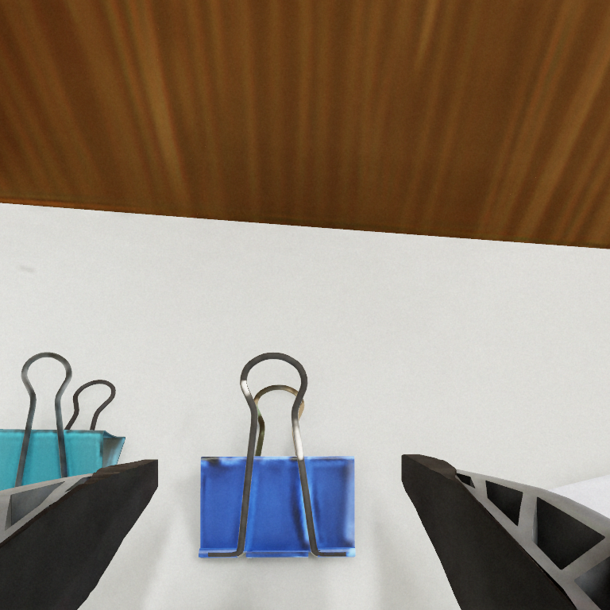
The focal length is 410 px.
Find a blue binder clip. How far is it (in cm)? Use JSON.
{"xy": [321, 486], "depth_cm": 13.7}
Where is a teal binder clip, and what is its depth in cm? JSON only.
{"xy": [101, 449], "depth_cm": 14.7}
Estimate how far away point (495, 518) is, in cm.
6.9
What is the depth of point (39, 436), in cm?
14.7
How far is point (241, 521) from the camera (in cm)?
13.4
